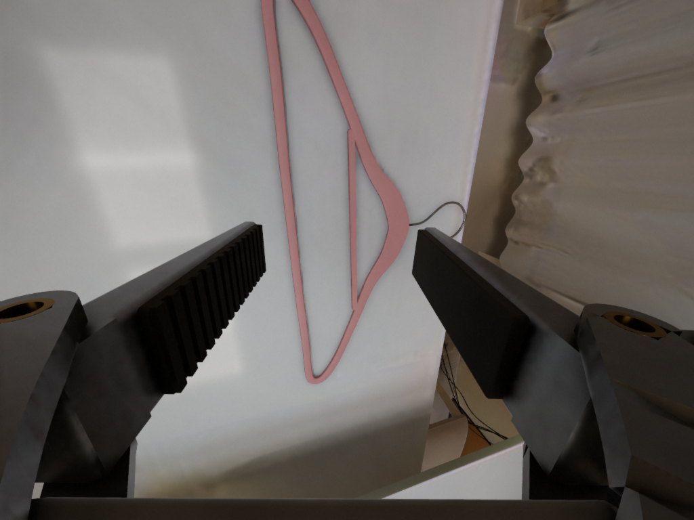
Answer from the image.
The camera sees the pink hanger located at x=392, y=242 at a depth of 29.4 cm.
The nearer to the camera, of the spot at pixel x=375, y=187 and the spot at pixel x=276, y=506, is the spot at pixel x=276, y=506.
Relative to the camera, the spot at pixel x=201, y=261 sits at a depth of 6.4 cm.
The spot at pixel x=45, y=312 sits 3.2 cm from the camera.
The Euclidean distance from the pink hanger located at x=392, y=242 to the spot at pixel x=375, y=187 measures 6.7 cm.
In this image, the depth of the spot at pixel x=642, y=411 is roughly 2.2 cm.
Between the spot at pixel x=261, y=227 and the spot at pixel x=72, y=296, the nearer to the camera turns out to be the spot at pixel x=72, y=296.
